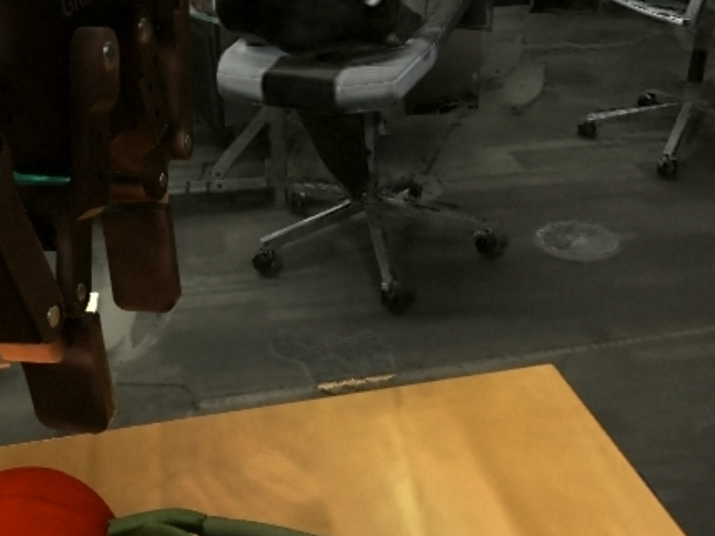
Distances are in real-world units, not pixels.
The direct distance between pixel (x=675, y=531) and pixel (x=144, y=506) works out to 23.5 cm.
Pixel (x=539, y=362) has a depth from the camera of 194.8 cm.
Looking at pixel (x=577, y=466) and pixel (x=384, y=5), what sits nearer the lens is pixel (x=577, y=466).
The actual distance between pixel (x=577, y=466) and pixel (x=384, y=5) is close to 131.9 cm.
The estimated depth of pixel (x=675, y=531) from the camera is 38.2 cm.
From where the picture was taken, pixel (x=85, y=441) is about 42.3 cm away.
